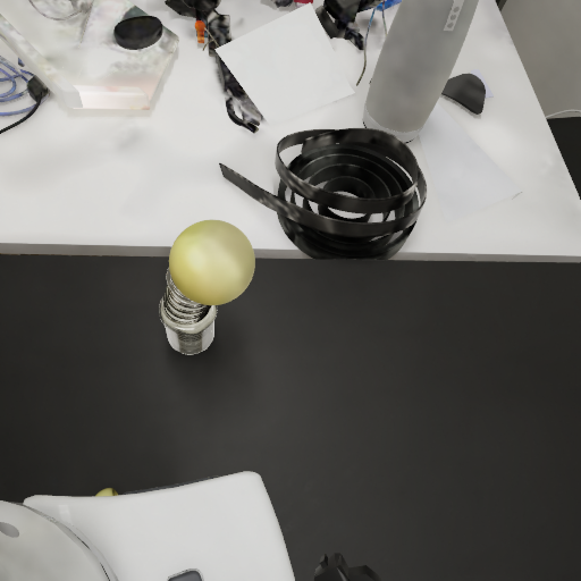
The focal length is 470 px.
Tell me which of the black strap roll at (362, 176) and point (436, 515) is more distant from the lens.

Between the black strap roll at (362, 176) and point (436, 515), the more distant from the lens is the black strap roll at (362, 176).

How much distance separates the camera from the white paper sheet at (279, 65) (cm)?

The scene depth at the white paper sheet at (279, 65) is 75 cm.

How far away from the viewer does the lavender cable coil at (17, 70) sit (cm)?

From where the picture was taken, the lavender cable coil at (17, 70) is about 68 cm away.

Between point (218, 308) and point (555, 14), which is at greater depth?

Between point (218, 308) and point (555, 14), the more distant from the lens is point (555, 14).

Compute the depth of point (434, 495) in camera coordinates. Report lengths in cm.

Measured from the camera, point (434, 495) is 47 cm away.

